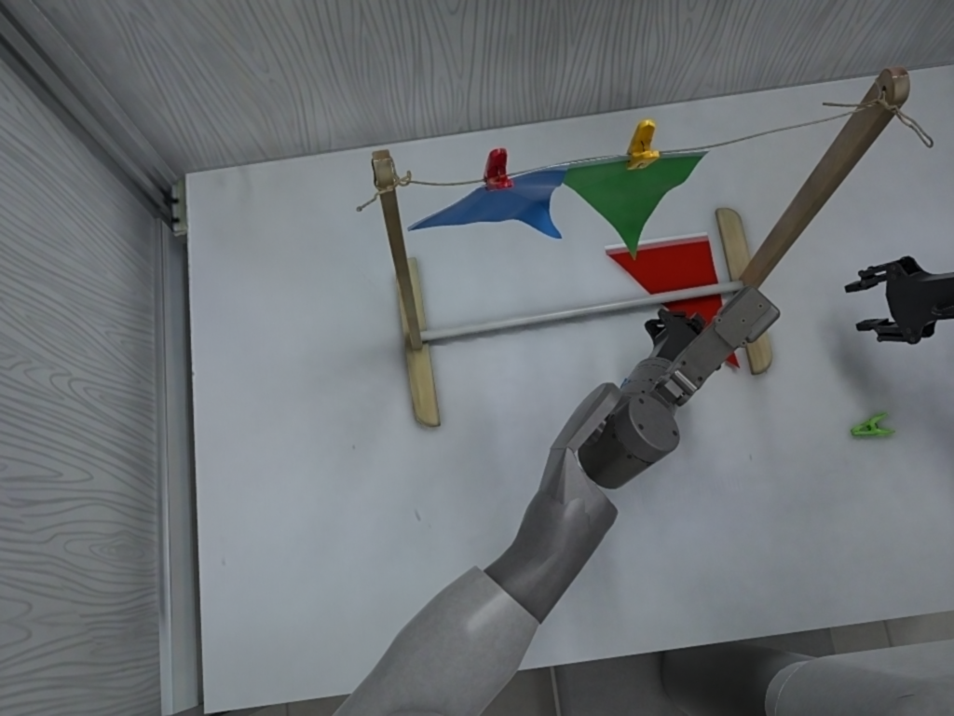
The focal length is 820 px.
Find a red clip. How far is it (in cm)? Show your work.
Position in the image: (491, 172)
Endpoints: (492, 150), (499, 189)
Apparent size = √((499 − 492)² + (189 − 150)²) = 40 px
Real size ≈ 2.8 cm
Distance from the camera = focal length × real size ÷ apparent size = 820 × 2.8 ÷ 40 = 57.4 cm
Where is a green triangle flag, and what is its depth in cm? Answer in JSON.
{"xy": [625, 212], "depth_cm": 76.0}
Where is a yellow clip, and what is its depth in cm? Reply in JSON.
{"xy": [641, 143], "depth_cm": 62.9}
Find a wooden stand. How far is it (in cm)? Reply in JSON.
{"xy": [879, 116], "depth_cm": 62.2}
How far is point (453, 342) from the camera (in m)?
1.044
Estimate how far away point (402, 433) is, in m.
1.014
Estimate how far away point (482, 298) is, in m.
1.059
